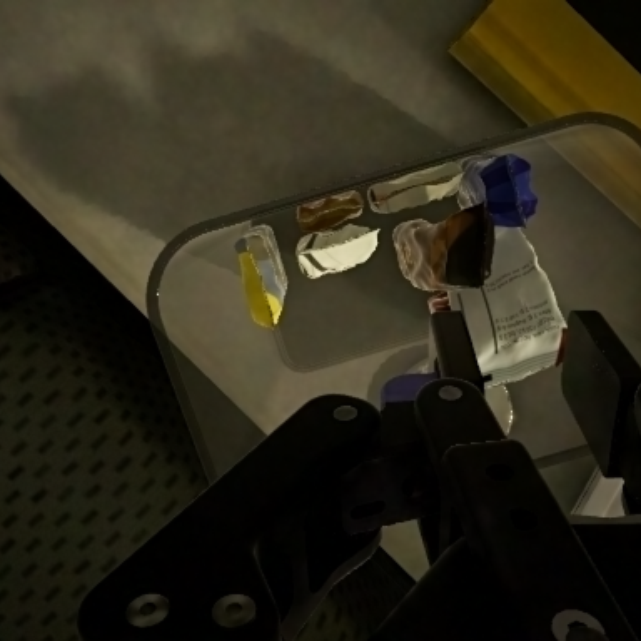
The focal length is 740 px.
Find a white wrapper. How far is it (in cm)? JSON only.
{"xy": [323, 257], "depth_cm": 28.1}
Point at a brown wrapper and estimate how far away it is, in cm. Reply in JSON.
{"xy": [444, 244], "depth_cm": 27.5}
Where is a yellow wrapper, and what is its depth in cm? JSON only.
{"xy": [262, 256], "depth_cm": 28.9}
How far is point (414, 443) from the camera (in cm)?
12.3
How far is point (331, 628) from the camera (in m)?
0.48
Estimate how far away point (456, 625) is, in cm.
8.3
